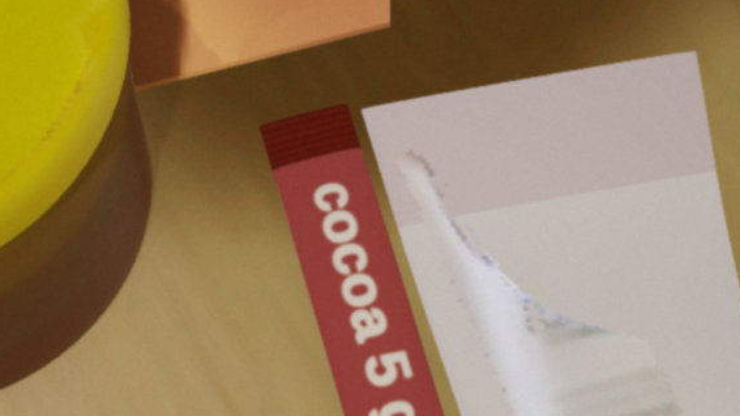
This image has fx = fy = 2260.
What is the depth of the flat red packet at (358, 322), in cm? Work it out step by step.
True size ≈ 1.7 cm
Edges: (319, 334), (411, 308)
Size in the image = √((411 - 319)² + (334 - 308)²) = 96 px
Distance = focal length × true size / size in the image = 2260 × 1.7 / 96 = 40.0 cm
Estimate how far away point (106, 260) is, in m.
0.405
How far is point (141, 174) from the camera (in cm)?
41.3
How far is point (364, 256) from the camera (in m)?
0.419
